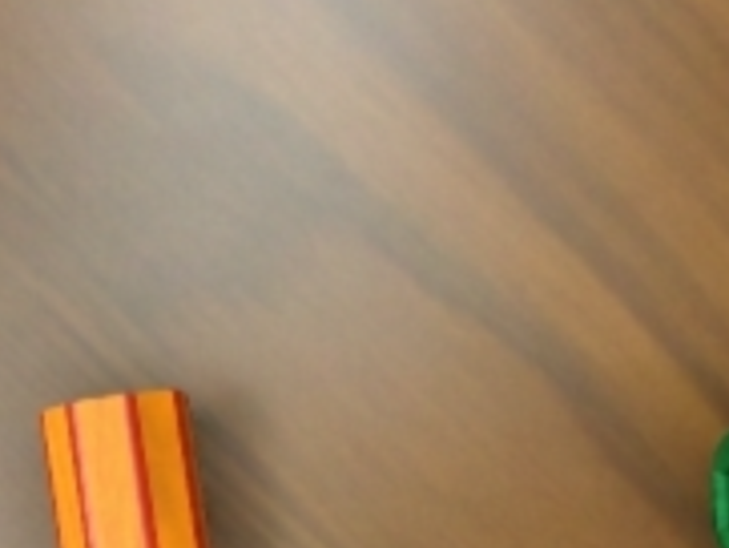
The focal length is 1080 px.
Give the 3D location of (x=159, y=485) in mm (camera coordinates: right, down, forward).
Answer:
(-29, 30, 149)

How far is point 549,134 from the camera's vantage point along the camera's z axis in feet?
0.584

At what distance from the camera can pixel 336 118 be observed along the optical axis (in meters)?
0.178

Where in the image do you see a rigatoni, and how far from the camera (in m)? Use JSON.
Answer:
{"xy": [118, 477], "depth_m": 0.147}

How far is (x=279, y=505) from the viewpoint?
0.167 meters

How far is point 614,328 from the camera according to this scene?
0.567 ft

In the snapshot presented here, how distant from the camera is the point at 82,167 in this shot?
177 mm

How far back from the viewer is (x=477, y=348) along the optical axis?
17.2cm

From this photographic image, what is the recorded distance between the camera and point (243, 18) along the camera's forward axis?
7.13 inches

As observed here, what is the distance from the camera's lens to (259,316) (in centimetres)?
17.3
